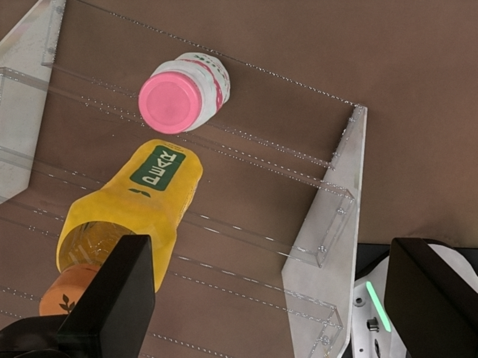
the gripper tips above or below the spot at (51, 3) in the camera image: below
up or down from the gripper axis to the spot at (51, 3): up
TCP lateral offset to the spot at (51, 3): 0.198 meters left
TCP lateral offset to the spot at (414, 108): 0.195 meters right
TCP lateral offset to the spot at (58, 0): 0.197 meters left
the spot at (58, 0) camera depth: 0.399 meters
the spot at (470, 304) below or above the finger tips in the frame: below
